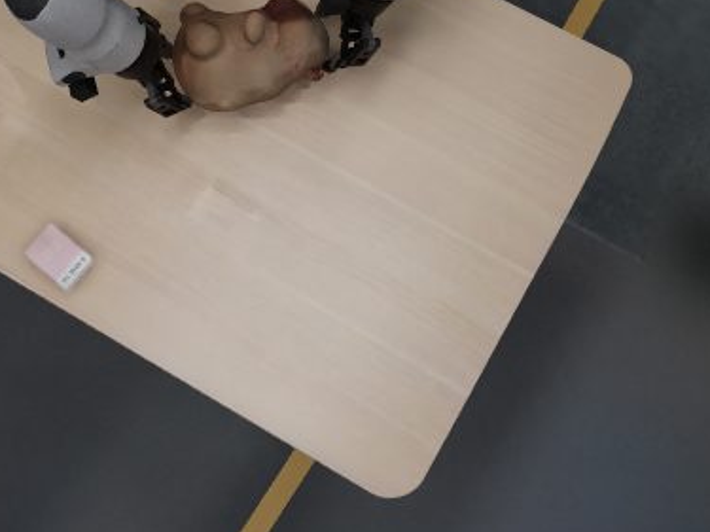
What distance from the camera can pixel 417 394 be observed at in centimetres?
125.9

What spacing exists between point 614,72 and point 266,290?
576 millimetres

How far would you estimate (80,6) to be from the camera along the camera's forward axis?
1018 mm

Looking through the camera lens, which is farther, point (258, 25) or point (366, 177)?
point (366, 177)

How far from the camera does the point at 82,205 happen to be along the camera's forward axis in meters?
1.302

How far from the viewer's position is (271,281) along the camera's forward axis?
128.7 centimetres

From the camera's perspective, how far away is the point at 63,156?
131.8cm

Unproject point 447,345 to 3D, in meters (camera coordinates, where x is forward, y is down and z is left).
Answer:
(1.276, 0.104, -0.121)

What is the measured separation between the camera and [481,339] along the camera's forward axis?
1280 millimetres

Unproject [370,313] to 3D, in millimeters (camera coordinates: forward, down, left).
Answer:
(1282, 63, -20)

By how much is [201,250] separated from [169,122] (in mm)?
194

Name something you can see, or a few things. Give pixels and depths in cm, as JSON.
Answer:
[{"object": "brown capybara", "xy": [239, 46], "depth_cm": 124.8}]

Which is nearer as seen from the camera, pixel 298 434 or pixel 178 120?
pixel 298 434

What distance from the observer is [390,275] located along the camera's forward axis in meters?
1.296

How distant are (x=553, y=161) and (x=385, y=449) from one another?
17.92 inches

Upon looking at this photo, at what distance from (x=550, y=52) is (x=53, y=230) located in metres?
0.733

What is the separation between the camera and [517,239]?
131.6cm
